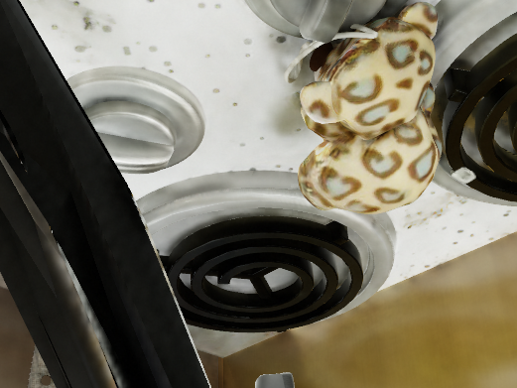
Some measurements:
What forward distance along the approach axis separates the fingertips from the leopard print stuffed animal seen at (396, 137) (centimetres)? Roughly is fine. 8 cm
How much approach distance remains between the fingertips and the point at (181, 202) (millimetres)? 148 mm
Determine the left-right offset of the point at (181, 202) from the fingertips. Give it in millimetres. left: 82 mm
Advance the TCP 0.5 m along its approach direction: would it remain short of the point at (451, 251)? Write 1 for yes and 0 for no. 0
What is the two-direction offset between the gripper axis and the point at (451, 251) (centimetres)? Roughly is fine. right: 4 cm, down: 3 cm
